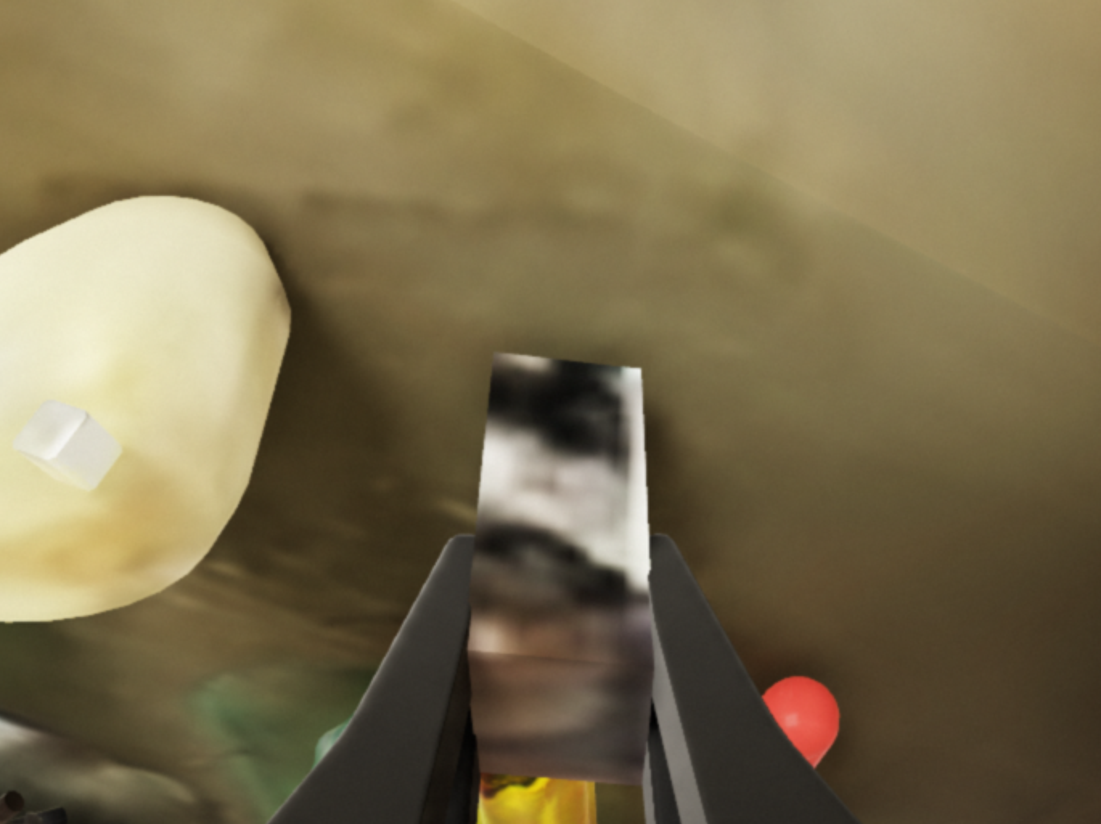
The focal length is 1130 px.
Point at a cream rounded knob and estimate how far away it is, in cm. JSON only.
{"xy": [116, 334], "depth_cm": 10.1}
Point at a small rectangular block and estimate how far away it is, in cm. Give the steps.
Position in the image: (563, 554)
Edge pixels: (560, 359), (560, 779)
Span in pixels = 779 - 359 = 420 px
True span ~ 4.5 cm
Distance = focal length * true span / span in pixels = 1130 * 4.5 / 420 = 12.1 cm
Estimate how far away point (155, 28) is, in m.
0.110
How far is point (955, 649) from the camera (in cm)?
17.5
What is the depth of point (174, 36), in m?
0.111
